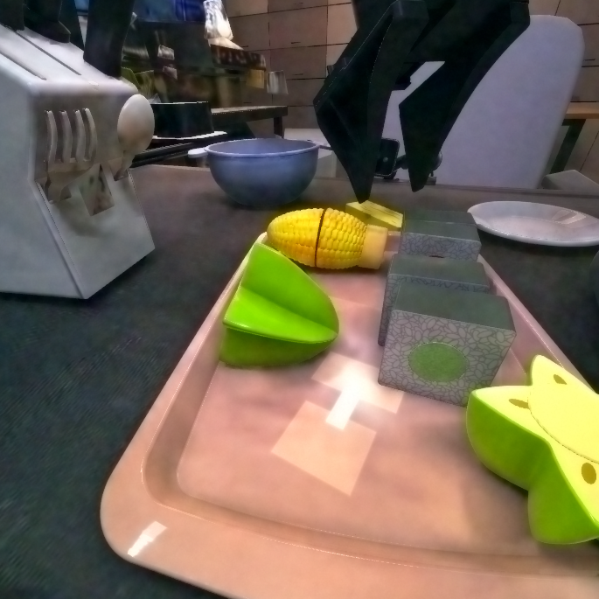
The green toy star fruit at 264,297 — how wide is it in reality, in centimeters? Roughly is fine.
Just about 4 cm.
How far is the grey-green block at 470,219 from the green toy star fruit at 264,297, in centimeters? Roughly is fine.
12 cm or so.
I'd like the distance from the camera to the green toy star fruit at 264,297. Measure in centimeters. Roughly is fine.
It's about 12 cm away.
